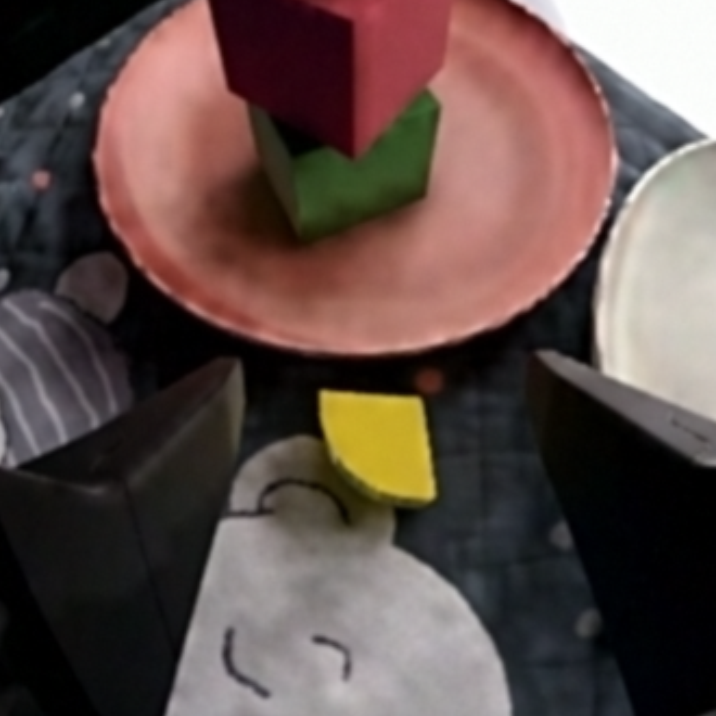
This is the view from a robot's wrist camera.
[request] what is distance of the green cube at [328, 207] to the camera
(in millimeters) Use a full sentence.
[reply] In camera coordinates, the green cube at [328, 207] has a depth of 185 mm.
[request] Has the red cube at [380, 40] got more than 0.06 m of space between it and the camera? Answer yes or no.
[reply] yes
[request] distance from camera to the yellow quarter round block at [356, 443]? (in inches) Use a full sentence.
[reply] The estimated depth of the yellow quarter round block at [356, 443] from the camera is 6.2 in.
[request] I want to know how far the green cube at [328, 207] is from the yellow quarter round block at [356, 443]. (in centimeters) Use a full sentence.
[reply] The actual distance between the green cube at [328, 207] and the yellow quarter round block at [356, 443] is close to 7.8 cm.
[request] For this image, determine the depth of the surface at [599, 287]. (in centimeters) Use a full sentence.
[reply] Along the camera's viewing axis, the surface at [599, 287] is 17.1 cm out.
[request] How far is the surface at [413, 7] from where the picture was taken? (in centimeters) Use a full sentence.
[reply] The distance from the camera to the surface at [413, 7] is 12.5 cm.
